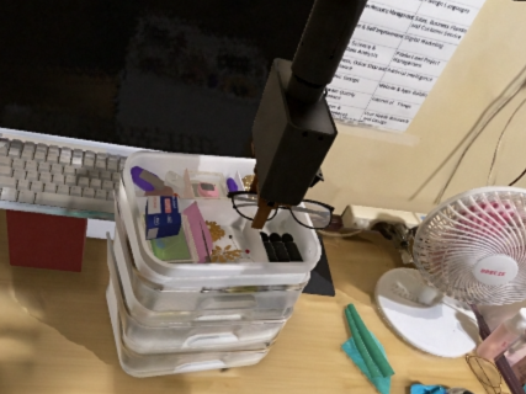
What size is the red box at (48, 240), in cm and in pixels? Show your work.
Actual size ≈ 11.7 cm
Edge pixels: (7, 237), (84, 244)
Size in the image = sqrt((84 - 7)^2 + (244 - 237)^2) = 77 px
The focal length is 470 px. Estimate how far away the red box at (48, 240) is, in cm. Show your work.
Depth = focal length * actual size / size in the image = 470 * 11.7 / 77 = 71.4 cm
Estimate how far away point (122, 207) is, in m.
0.63
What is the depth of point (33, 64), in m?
0.63
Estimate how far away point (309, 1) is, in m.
0.60
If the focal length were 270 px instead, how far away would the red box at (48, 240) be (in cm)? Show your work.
Depth = focal length * actual size / size in the image = 270 * 11.7 / 77 = 41.0 cm
